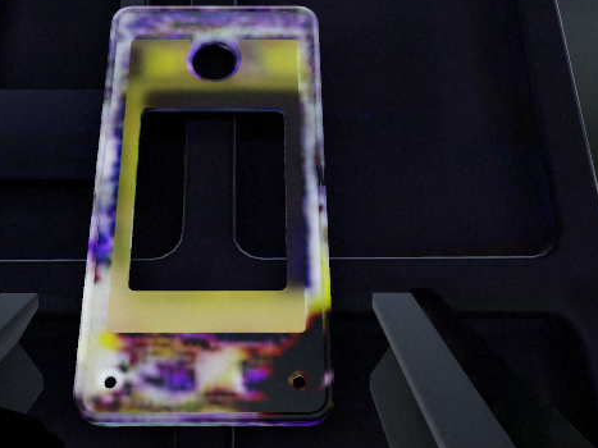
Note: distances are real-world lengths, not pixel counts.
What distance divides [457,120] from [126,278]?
0.099 m

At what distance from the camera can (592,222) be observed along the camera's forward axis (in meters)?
0.172

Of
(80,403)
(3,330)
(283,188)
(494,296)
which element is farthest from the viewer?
(283,188)

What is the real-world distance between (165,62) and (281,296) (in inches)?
2.63

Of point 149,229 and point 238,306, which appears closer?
point 238,306

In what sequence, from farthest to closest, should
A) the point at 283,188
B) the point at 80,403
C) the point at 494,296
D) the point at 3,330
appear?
1. the point at 283,188
2. the point at 494,296
3. the point at 80,403
4. the point at 3,330

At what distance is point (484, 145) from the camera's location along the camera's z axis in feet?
0.636

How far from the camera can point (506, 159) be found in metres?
0.193

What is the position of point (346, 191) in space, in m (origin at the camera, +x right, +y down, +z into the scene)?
(0.012, -0.008, 0.186)

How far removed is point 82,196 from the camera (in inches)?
7.17

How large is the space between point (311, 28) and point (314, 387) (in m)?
0.090

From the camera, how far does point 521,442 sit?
3.31 inches

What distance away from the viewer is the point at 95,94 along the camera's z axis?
188 millimetres

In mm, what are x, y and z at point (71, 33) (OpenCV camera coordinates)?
(-65, -54, 202)

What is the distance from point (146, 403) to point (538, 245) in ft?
0.338

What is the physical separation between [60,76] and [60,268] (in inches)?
2.50

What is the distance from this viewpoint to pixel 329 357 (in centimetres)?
14.9

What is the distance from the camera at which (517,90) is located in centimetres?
19.6

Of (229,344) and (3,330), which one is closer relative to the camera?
(3,330)

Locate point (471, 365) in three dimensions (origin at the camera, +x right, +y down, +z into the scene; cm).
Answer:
(2.5, 2.0, 10.6)

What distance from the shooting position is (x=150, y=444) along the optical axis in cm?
15.9

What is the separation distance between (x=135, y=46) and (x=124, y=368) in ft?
0.264

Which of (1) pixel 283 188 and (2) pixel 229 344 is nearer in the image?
(2) pixel 229 344
